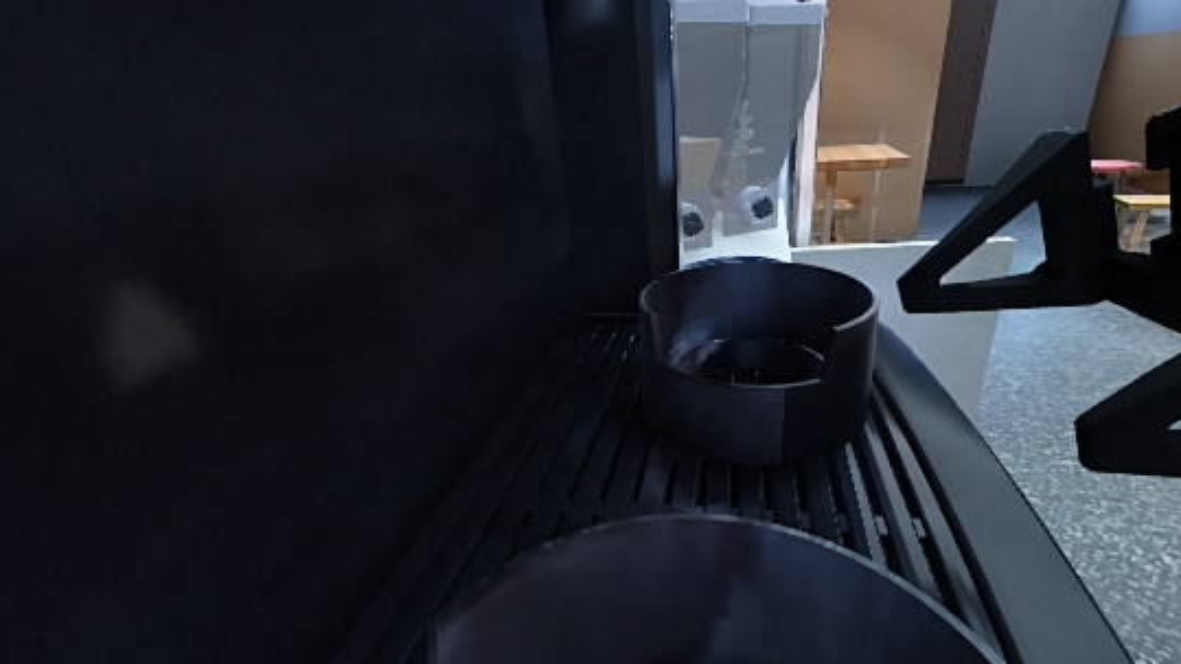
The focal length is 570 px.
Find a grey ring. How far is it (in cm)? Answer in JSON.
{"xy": [818, 323], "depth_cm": 19.5}
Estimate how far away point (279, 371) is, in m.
0.096
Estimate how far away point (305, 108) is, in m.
0.101
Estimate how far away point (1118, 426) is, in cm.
12.2
